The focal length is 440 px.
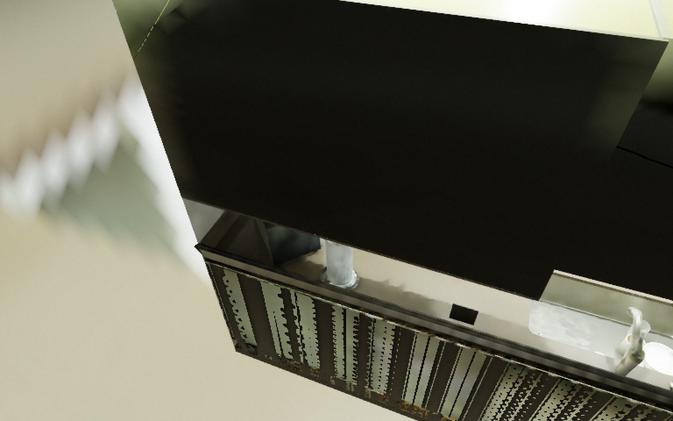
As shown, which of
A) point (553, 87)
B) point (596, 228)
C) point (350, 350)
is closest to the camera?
point (553, 87)

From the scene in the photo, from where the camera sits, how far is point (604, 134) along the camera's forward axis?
3.619ft

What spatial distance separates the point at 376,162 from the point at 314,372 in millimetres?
1818

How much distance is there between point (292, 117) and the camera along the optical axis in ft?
4.740

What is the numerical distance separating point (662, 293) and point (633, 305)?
918mm

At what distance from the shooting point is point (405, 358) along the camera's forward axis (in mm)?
2206

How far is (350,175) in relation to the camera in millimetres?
1516

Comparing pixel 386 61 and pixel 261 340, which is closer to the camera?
pixel 386 61

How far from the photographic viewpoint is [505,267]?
4.993ft

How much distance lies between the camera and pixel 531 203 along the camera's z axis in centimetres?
131.5

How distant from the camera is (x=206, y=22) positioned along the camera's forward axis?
1.331 metres

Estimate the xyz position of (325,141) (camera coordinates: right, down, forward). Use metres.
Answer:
(-0.036, -0.226, 1.459)

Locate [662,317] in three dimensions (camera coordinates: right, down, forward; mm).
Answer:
(1567, 515, 2132)

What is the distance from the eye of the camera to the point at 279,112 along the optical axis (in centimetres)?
145.4

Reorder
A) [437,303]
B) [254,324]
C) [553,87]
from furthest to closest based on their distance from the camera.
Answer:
[254,324] → [437,303] → [553,87]

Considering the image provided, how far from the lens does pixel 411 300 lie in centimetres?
208.9

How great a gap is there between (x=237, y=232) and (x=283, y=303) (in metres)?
0.465

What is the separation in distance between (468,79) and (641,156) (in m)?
0.483

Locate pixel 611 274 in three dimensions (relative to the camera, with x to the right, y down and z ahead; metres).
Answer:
(0.861, 0.199, 1.392)

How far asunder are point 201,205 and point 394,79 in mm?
1296

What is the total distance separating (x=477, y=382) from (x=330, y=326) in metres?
0.750

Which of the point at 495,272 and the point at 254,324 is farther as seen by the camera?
the point at 254,324

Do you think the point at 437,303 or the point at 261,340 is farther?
the point at 261,340
